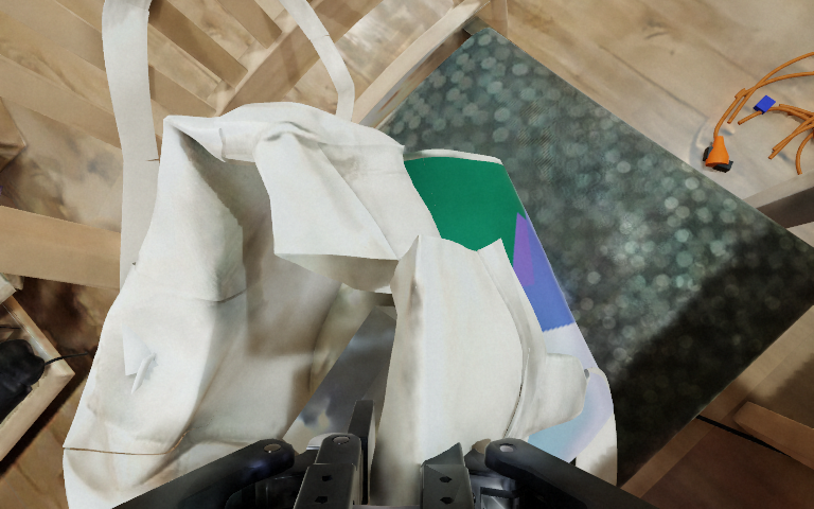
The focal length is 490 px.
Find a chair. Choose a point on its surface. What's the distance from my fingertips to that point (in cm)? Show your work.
Where the fingertips would meet: pixel (395, 426), depth ≈ 18.9 cm
Chair: pixel (750, 420), depth ≈ 77.0 cm
Forward = object depth - fingertip depth = 77.0 - 18.9 = 58.1 cm
Right of the fingertips ≈ 54.0 cm
Down from the fingertips ≈ 19.3 cm
Total distance = sqrt(forward^2 + right^2 + down^2) = sqrt(58.1^2 + 54.0^2 + 19.3^2) = 81.6 cm
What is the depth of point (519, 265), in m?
0.30
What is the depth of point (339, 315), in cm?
45.2
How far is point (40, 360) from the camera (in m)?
0.94
